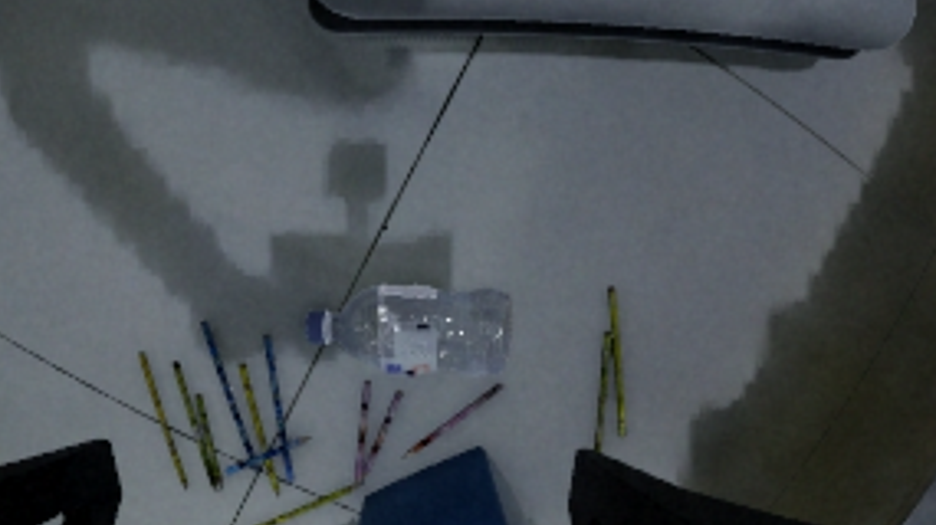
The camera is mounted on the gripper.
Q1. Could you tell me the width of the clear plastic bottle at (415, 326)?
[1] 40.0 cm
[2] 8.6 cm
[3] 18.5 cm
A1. [2] 8.6 cm

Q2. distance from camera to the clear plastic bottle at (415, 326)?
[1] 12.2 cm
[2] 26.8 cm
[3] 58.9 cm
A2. [3] 58.9 cm

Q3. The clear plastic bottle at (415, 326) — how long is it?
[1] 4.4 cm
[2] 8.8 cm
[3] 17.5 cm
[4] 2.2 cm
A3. [3] 17.5 cm

